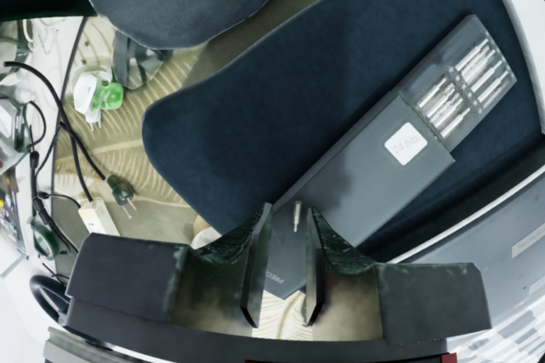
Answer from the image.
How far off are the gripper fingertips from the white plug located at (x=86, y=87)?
Looks like 0.336 m.
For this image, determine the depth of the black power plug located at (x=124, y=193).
About 0.364 m from the camera.
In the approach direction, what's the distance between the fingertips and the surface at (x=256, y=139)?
Still 0.029 m.
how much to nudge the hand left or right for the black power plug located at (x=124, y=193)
About 0.276 m to the left, I think.
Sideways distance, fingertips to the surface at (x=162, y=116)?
0.077 m to the left, approximately.
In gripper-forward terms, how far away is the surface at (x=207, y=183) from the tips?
About 0.017 m, forward only.
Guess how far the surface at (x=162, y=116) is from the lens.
About 0.139 m.
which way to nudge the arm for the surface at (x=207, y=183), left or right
I'd say left.
